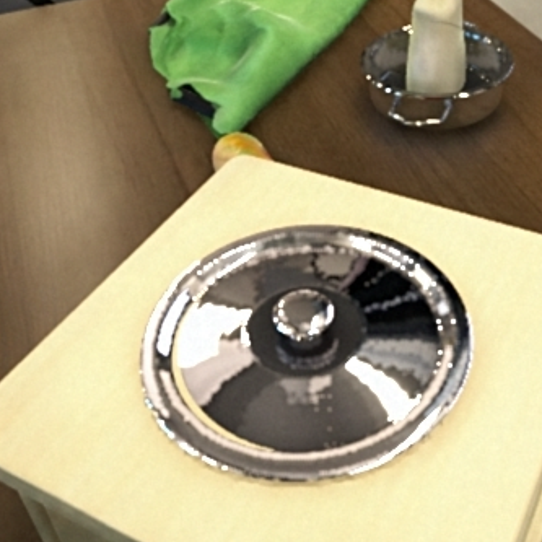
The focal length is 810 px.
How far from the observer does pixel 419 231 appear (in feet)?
0.92

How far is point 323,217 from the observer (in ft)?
0.95

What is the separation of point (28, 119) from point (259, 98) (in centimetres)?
16.5

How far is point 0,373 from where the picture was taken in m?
0.41

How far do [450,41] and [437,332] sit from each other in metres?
0.30

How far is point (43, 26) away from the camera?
68.6 cm

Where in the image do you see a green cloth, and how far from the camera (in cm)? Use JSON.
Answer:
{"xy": [280, 7], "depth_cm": 66.7}

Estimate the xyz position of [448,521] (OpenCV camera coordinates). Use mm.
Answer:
(43, 60, 202)

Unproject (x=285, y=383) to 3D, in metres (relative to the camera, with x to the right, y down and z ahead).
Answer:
(0.005, 0.031, 0.234)

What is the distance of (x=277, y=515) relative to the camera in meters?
0.21

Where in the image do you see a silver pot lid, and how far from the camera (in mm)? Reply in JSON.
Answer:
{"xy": [368, 321], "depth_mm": 247}

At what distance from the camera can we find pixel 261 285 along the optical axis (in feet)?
0.87

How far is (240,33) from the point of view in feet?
2.00

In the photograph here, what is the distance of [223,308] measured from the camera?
26.0cm

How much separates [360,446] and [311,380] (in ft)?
0.08

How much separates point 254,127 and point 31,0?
0.992 feet
